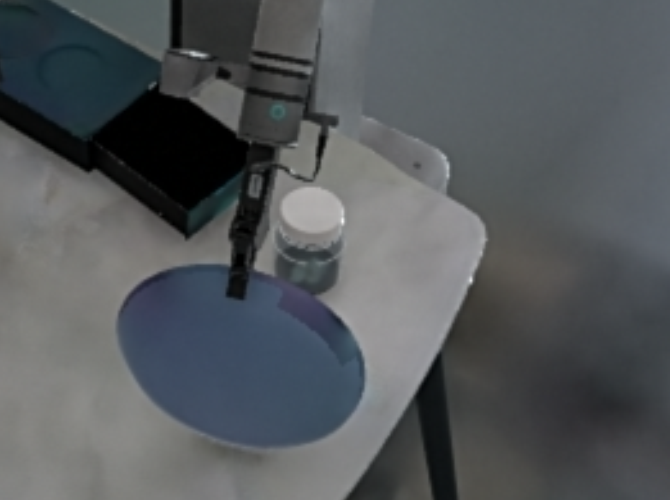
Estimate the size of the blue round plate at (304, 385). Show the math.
True size ≈ 24.3 cm
Opposite edges: (126, 299), (352, 412)
Apparent size = √((352 − 126)² + (412 − 299)²) = 253 px
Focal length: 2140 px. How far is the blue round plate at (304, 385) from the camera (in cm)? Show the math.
Depth = focal length × true size / apparent size = 2140 × 24.3 / 253 = 205.5 cm
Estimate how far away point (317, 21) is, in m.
1.94
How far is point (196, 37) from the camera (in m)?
2.80
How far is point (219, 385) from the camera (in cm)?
205.4
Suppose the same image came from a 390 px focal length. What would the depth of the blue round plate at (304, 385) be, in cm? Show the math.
Depth = focal length × true size / apparent size = 390 × 24.3 / 253 = 37.5 cm
